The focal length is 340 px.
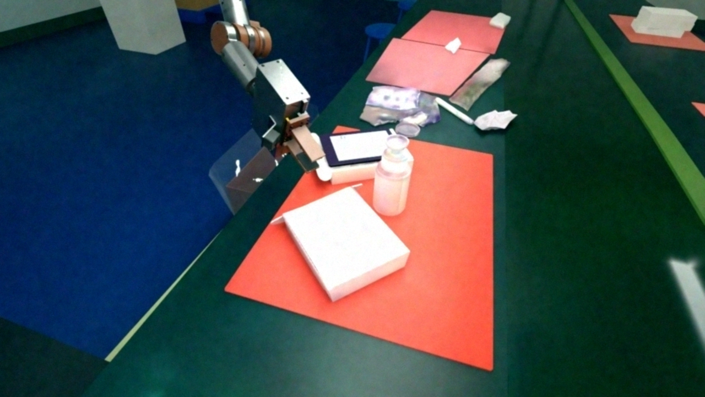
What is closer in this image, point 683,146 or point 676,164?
point 676,164

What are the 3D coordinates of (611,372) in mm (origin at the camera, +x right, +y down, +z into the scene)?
(316, 213, 417)

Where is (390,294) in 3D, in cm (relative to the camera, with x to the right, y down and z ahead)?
(5.4, 13.7, 49.0)

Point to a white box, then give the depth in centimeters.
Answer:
(333, 251), 50.4 centimeters

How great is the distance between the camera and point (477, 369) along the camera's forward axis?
0.416m

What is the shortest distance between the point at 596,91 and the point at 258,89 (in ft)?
3.436

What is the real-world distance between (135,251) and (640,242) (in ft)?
5.597

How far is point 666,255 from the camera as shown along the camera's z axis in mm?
560

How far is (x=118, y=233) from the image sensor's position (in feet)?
5.127

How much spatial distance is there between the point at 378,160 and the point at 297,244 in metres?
0.237

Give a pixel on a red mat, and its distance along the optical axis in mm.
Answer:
(469,38), 1420 mm

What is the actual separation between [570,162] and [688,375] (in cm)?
45.6

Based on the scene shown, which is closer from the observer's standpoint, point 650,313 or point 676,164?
point 650,313

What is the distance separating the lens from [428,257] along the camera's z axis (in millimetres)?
542

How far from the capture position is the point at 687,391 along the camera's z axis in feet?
1.323

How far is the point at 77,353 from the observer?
77.4cm

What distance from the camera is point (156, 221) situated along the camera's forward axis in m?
1.626

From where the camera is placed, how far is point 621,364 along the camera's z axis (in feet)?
1.395

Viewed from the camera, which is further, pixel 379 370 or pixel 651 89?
pixel 651 89
